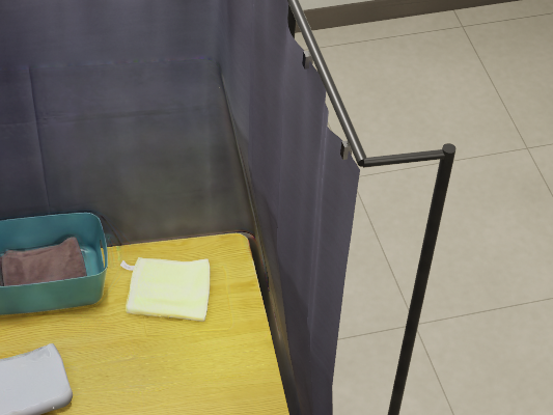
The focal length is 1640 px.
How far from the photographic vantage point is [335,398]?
15.092ft

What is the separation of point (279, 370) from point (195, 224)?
409 millimetres

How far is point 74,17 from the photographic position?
136.20 inches

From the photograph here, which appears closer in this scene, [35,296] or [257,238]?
[35,296]

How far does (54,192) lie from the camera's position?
3803 millimetres

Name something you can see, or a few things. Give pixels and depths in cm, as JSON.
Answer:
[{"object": "pale yellow folded towel", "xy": [166, 295], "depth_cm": 384.0}, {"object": "teal plastic bin", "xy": [0, 301], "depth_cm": 373.2}, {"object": "light grey folded towel", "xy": [32, 382], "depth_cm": 363.0}]

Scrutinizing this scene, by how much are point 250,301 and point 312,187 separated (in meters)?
0.94

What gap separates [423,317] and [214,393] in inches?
50.18

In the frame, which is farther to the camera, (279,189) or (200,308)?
(200,308)

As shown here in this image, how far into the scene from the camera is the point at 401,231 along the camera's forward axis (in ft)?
16.52

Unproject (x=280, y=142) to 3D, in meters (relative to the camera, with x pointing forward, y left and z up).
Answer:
(3.174, -0.008, 0.125)

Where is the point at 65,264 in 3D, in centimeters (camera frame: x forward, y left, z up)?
(384.7, 49.3, -13.2)

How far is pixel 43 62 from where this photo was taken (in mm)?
3534

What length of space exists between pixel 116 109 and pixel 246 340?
611 millimetres

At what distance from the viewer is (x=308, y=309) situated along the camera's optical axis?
10.281 ft

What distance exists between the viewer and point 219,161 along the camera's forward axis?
3.84 meters

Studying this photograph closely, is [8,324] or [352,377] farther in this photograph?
[352,377]

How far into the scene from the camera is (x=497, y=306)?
486.4cm
